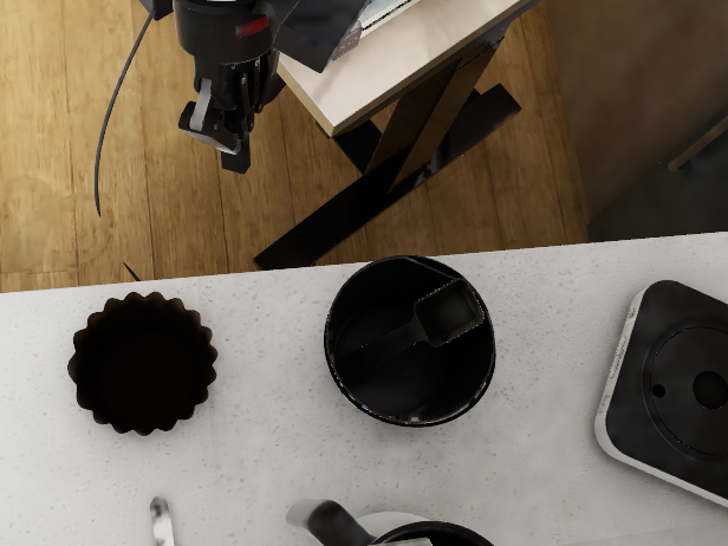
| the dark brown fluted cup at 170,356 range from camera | 83.0 cm |
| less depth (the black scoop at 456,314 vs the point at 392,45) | the black scoop at 456,314 |
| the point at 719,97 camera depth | 136.9 cm |
